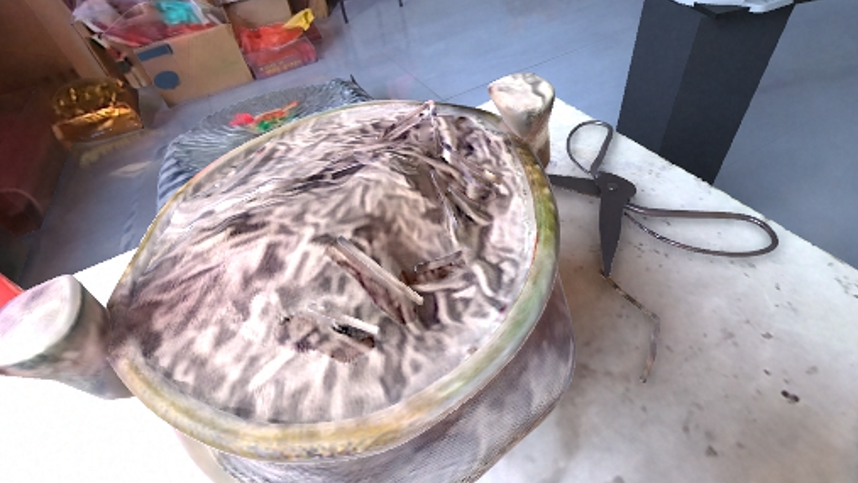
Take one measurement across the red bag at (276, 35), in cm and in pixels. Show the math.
Real size ≈ 29.9 cm
Edge pixels: (242, 40), (302, 32)
Size in the image = sqrt((302 - 242)^2 + (40 - 32)^2) = 61 px
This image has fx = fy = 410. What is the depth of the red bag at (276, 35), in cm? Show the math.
Distance = focal length * real size / size in the image = 410 * 29.9 / 61 = 201.0 cm
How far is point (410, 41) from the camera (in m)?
2.004
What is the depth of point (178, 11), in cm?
173.9
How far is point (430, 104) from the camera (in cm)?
20.1
